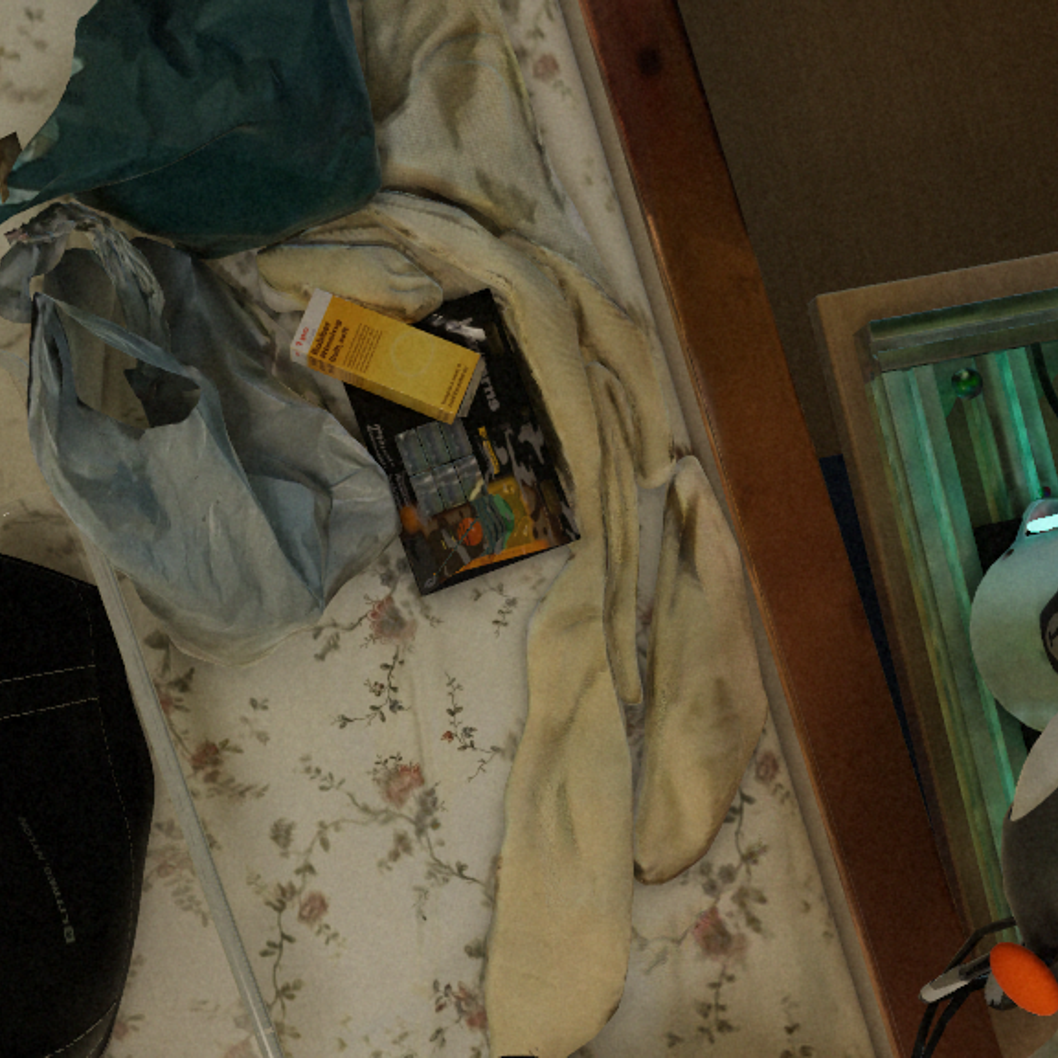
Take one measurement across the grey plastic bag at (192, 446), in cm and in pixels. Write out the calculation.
Real size ≈ 32.0 cm
Edges: (31, 217), (317, 623)
Apparent size = sqrt((317 - 31)^2 + (623 - 217)^2) = 497 px
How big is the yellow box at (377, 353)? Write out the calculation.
Real size ≈ 13.4 cm
Edges: (301, 323), (475, 393)
Apparent size = sqrt((475 - 301)^2 + (393 - 323)^2) = 188 px
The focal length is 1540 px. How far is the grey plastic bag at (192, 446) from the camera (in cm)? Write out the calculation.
Depth = focal length * real size / apparent size = 1540 * 32.0 / 497 = 99.2 cm
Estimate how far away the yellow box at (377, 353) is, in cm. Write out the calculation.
Depth = focal length * real size / apparent size = 1540 * 13.4 / 188 = 109.8 cm
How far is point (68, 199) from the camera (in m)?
1.190
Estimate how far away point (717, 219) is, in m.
1.051
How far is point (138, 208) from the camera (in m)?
1.056
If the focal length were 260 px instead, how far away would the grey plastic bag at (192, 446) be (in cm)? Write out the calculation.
Depth = focal length * real size / apparent size = 260 * 32.0 / 497 = 16.7 cm
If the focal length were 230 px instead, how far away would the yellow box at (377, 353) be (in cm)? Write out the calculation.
Depth = focal length * real size / apparent size = 230 * 13.4 / 188 = 16.4 cm
